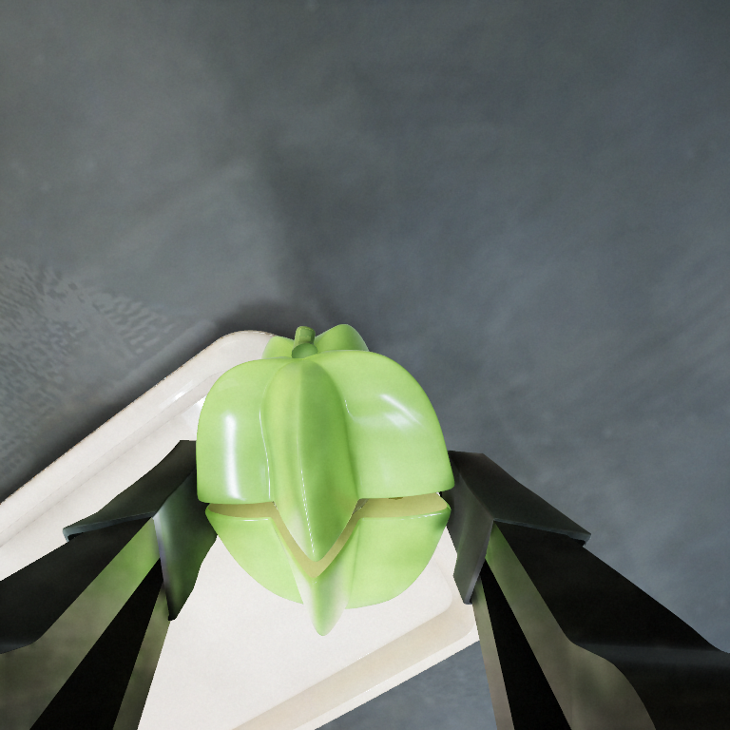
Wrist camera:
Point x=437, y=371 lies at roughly 16.5cm from the camera.
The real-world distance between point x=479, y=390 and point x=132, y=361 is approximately 11.1cm.
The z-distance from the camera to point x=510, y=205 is 14.6cm.
